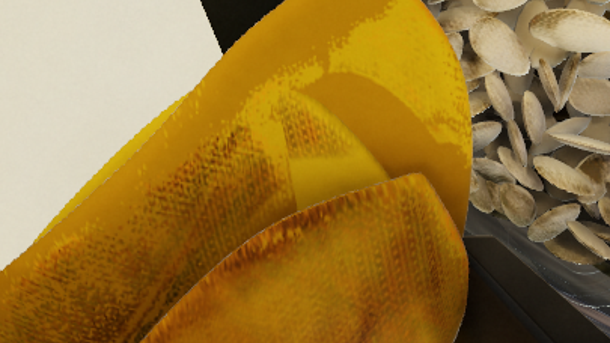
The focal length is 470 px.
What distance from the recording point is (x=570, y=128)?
5.52 inches

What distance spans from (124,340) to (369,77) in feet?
0.152

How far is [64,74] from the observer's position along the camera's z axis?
0.152 metres

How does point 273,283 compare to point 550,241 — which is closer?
point 273,283

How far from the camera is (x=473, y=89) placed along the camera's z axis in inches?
5.27

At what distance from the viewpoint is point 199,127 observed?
5.5cm

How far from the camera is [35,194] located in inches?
6.48

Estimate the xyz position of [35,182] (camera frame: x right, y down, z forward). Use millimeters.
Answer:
(-99, 4, 163)

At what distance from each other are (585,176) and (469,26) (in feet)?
0.175

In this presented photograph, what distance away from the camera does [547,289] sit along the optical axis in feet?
0.193

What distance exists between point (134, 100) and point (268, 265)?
12.3 cm

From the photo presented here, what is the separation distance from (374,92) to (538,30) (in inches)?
3.43

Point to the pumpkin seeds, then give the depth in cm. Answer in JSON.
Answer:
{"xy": [564, 116], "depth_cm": 15.2}

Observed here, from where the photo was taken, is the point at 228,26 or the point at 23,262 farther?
the point at 228,26

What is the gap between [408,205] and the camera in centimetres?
5.9

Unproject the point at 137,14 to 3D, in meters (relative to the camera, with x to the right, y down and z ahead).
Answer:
(-0.056, -0.053, 0.150)

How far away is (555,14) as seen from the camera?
0.406 feet
